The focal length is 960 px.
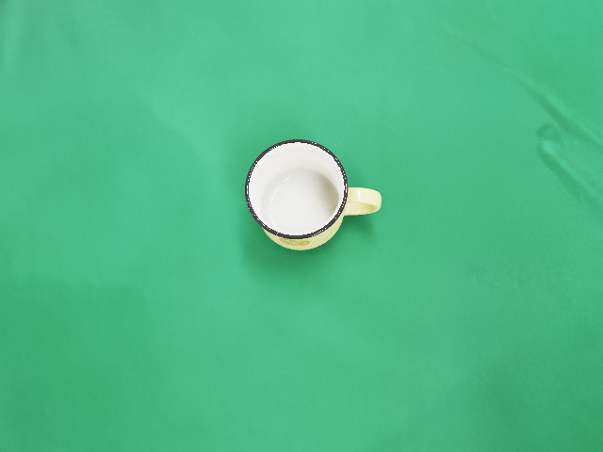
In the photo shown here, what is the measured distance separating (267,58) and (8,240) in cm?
32.5

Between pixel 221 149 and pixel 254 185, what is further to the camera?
pixel 221 149

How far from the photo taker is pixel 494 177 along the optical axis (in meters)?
0.964

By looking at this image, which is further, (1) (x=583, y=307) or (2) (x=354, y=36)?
(2) (x=354, y=36)

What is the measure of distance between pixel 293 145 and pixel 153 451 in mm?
322

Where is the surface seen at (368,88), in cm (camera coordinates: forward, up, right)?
(99.3, 14.2, 7.0)

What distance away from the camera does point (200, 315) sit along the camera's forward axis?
0.945 metres

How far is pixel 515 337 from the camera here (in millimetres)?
925

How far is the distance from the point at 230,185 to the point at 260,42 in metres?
0.159

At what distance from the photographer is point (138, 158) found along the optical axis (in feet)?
3.231

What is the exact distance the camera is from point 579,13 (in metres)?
1.001

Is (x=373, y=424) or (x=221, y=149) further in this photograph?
(x=221, y=149)

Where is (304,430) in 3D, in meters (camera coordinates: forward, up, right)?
(0.913, -0.196, 0.003)

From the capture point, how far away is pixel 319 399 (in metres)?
0.920

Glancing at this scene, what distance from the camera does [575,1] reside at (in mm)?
1005

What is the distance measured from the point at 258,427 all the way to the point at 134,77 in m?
0.384

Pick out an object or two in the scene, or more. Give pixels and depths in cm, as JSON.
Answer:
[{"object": "yellow mug", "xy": [282, 191], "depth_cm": 96.4}]

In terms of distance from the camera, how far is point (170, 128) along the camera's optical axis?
98.8 cm
